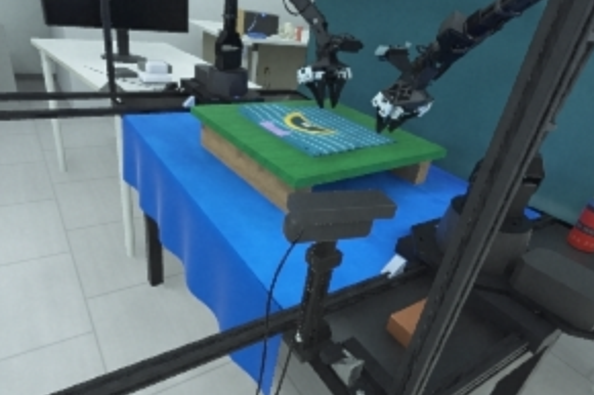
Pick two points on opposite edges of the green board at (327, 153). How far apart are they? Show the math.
Actual span ≈ 52.5 cm
Edges: (221, 159), (443, 148)
Span in pixels = √((443 − 221)² + (159 − 148)²) = 222 px
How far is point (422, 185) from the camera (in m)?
0.968
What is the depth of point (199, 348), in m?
0.437
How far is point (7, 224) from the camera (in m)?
1.790
